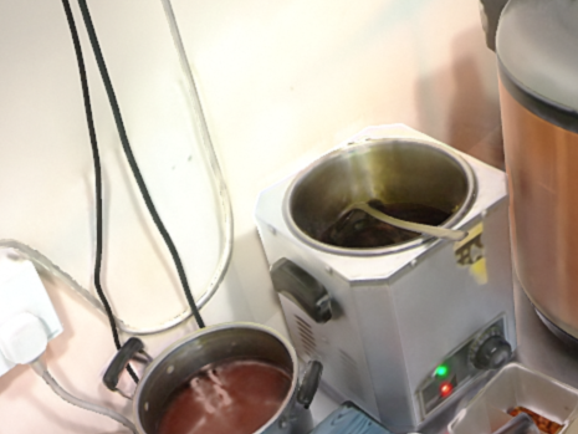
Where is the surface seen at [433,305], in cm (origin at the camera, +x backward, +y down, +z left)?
(-86.9, 8.8, -14.4)

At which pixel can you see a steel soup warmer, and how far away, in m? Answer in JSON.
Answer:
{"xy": [368, 328], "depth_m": 0.858}

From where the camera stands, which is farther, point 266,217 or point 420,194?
point 420,194

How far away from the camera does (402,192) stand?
1018mm

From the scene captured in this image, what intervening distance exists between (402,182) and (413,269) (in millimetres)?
206

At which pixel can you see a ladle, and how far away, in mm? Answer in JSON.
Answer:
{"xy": [413, 226], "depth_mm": 873}

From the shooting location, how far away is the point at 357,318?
2.794 ft

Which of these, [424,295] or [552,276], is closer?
[424,295]

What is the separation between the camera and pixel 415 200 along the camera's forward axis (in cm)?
101.9

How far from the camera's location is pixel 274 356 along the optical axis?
0.998m

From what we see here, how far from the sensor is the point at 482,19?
3.403ft

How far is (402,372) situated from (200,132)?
0.341m

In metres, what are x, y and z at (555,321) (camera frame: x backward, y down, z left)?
(-0.988, 0.119, -0.303)

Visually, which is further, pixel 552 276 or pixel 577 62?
pixel 552 276

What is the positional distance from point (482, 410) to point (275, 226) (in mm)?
286

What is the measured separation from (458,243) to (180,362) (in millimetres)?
356

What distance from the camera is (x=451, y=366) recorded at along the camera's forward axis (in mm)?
936

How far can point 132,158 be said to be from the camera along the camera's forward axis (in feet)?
2.945

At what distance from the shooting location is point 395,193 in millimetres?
1021
